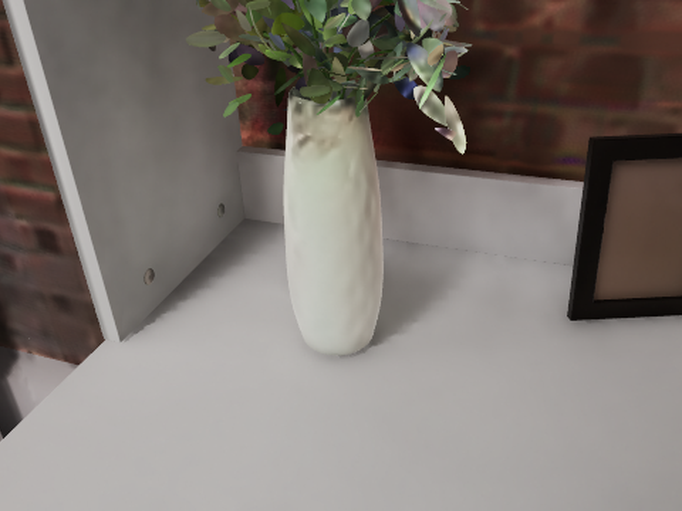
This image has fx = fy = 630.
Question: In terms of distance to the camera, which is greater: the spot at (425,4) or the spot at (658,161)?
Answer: the spot at (658,161)

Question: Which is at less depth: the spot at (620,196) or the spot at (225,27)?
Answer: the spot at (225,27)

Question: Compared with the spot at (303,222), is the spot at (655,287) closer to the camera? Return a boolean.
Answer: false

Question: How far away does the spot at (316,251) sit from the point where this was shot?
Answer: approx. 44.0 cm

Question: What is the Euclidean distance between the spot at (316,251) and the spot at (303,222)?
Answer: approx. 2.3 cm

